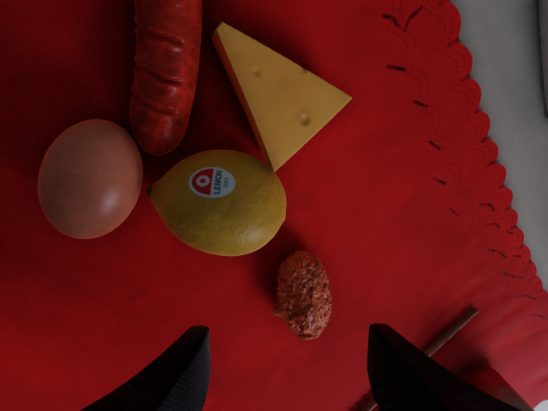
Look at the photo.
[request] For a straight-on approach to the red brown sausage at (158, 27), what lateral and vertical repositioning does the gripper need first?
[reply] 5.1 cm to the left, then 11.9 cm up
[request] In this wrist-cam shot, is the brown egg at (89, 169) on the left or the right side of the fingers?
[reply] left
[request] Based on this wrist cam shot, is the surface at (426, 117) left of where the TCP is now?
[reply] no
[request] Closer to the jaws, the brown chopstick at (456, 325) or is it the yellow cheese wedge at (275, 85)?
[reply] the yellow cheese wedge
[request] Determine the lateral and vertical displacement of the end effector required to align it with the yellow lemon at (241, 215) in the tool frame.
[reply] 2.0 cm to the left, then 4.3 cm up
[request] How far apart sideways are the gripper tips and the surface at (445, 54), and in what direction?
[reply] 9.4 cm to the right
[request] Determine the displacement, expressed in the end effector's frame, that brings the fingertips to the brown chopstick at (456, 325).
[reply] 15.8 cm to the right, then 8.9 cm down, then 15.8 cm forward
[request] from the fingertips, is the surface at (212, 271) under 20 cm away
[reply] yes
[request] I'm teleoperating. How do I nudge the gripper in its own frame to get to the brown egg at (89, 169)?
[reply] 8.1 cm to the left, then 6.3 cm up, then 2.6 cm forward
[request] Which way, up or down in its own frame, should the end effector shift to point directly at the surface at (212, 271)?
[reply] down
